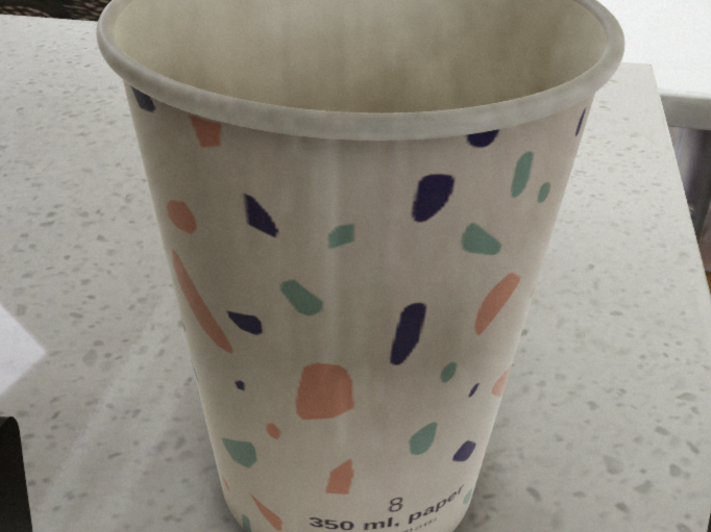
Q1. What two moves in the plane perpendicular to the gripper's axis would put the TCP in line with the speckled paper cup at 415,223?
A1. 0.4 inches right / 1.0 inches up

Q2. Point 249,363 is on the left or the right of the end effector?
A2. left

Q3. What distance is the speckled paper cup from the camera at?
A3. around 5.4 inches

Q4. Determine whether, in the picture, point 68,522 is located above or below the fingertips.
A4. below

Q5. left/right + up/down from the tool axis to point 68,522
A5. 2.5 inches left / 2.3 inches down

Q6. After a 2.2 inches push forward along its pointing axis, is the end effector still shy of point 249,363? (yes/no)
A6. no

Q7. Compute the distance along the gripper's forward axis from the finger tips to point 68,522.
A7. around 2.3 inches

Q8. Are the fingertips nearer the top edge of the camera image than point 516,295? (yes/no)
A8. no

